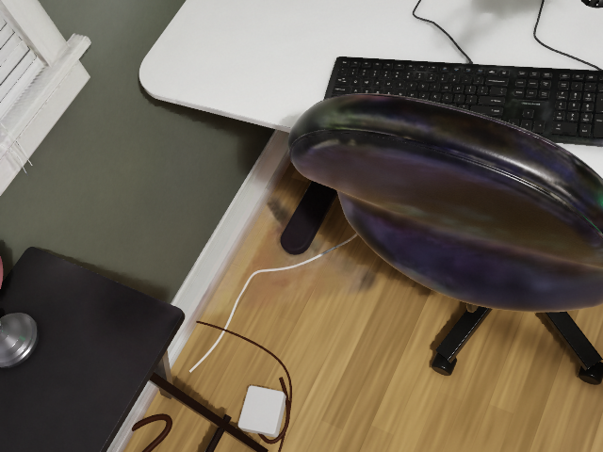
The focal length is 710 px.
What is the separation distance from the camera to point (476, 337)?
5.626ft

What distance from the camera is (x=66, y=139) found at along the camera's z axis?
1338 mm

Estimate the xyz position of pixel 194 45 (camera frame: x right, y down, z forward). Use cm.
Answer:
(-20.4, -34.4, 136.2)

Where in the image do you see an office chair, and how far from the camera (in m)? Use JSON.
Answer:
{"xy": [402, 162], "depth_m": 0.821}

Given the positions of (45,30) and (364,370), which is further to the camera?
(364,370)

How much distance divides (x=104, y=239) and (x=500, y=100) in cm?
86.5

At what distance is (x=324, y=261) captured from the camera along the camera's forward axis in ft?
6.287

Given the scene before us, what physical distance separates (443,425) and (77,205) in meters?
0.936

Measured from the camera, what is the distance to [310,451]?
1664 millimetres

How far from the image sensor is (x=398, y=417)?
1.659 meters

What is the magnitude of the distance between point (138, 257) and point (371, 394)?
63.7 cm

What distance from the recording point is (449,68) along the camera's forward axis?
1165mm

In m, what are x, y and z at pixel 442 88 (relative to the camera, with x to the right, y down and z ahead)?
(0.226, -0.222, 1.147)

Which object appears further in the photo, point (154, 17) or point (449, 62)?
point (154, 17)

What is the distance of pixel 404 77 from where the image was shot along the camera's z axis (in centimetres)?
117.4

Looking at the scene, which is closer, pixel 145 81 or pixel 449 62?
pixel 449 62

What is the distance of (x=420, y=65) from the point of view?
118.2cm

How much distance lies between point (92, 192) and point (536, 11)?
0.903 meters
